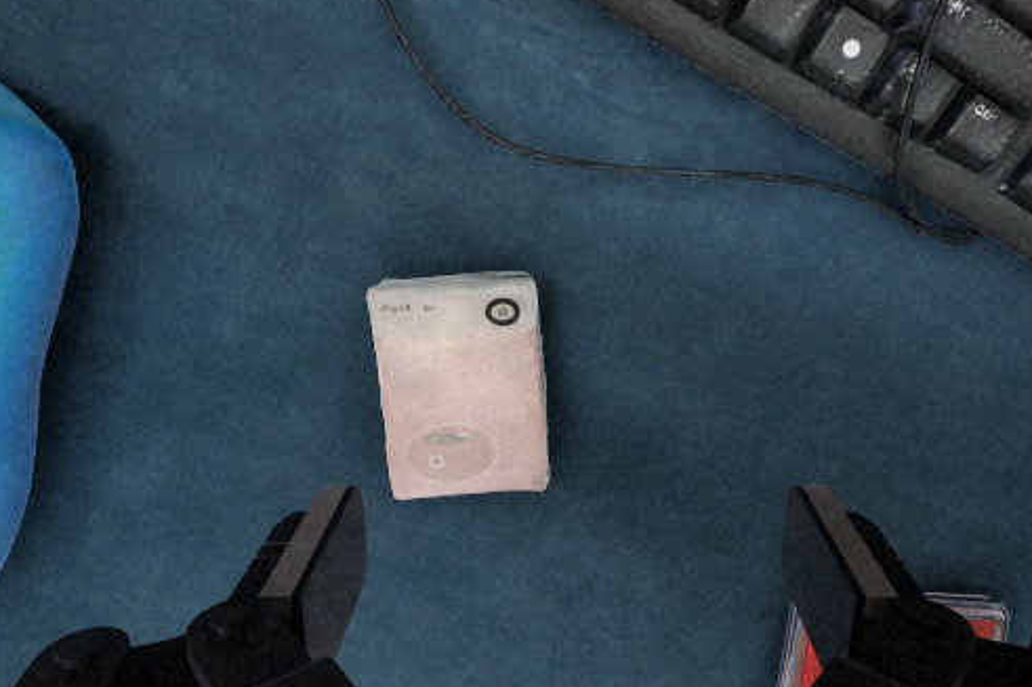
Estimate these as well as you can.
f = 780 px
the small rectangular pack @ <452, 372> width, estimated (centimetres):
5.4
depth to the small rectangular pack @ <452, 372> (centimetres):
25.0
